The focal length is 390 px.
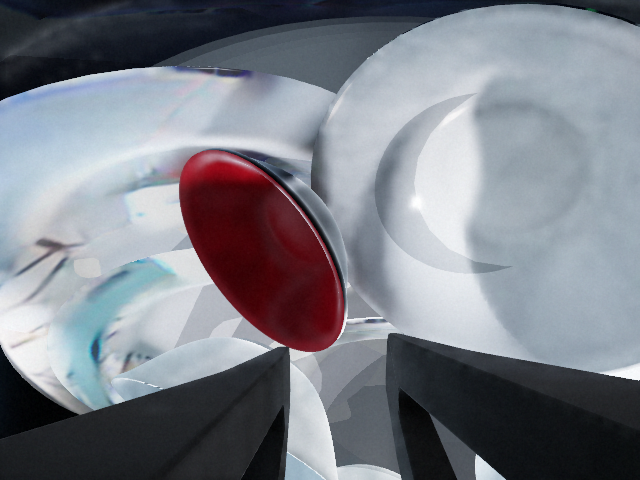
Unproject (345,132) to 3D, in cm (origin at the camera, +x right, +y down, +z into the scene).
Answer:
(1.0, -4.1, 15.1)

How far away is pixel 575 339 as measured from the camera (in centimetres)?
14.7

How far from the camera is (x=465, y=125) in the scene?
0.162m

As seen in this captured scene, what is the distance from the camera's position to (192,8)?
0.118m

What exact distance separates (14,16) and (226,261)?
119 millimetres

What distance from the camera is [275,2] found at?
0.120 metres

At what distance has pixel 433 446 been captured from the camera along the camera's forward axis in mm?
73

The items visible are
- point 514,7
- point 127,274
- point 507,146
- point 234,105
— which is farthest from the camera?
point 127,274

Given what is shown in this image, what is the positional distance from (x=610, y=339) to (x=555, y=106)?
85 millimetres

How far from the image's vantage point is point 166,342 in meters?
0.270

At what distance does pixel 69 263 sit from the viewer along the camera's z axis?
0.699 feet

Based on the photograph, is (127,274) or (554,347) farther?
(127,274)

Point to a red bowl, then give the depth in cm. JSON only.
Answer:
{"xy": [250, 211], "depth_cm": 18.8}

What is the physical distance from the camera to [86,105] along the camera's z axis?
11.8 centimetres

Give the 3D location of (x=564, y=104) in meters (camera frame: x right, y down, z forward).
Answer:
(0.086, -0.047, 0.137)

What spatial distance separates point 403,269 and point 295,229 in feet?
0.182

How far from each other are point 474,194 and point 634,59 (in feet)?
0.281

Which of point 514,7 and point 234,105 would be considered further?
point 234,105
